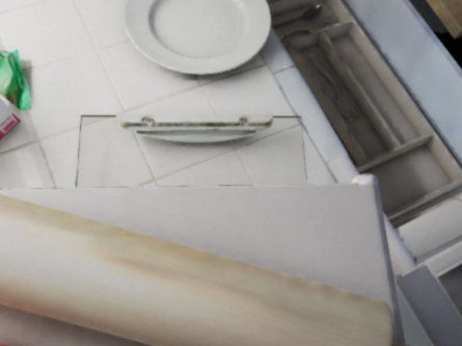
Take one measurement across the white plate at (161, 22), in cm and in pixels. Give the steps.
Real size ≈ 21.0 cm
Edge pixels: (123, 18), (270, 18)
Apparent size = 270 − 123 = 147 px
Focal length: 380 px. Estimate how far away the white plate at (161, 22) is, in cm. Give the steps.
Depth = focal length × real size / apparent size = 380 × 21.0 / 147 = 54.3 cm
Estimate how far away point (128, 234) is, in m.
0.211
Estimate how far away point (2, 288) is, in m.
0.194
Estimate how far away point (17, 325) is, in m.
0.233
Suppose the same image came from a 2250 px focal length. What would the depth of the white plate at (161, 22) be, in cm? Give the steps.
Depth = focal length × real size / apparent size = 2250 × 21.0 / 147 = 321.4 cm
